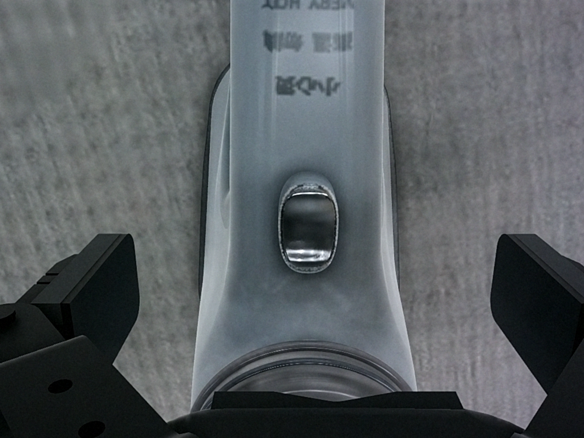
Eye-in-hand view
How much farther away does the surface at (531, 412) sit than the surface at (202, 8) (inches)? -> 2.1 inches.
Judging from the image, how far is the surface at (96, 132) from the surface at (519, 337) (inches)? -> 6.0 inches.
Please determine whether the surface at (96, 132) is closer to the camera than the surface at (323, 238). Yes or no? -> No.
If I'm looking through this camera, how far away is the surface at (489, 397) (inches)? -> 9.0 inches.
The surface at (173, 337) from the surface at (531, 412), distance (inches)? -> 6.1 inches.
